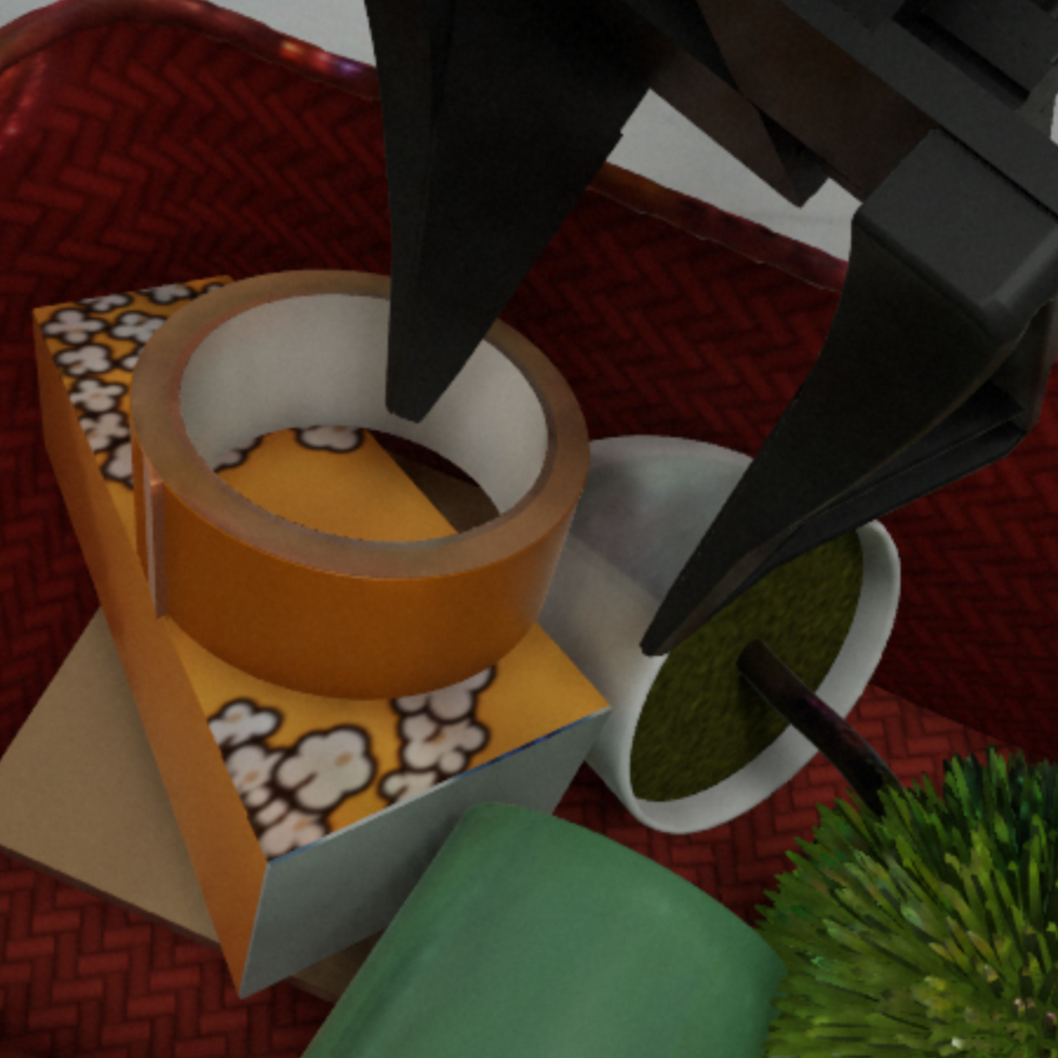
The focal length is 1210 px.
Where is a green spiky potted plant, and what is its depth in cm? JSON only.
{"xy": [1019, 1012], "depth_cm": 20.2}
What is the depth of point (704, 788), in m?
0.33
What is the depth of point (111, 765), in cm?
33.5
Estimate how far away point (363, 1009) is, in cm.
22.0
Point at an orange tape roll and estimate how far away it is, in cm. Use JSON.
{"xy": [506, 405], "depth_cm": 28.1}
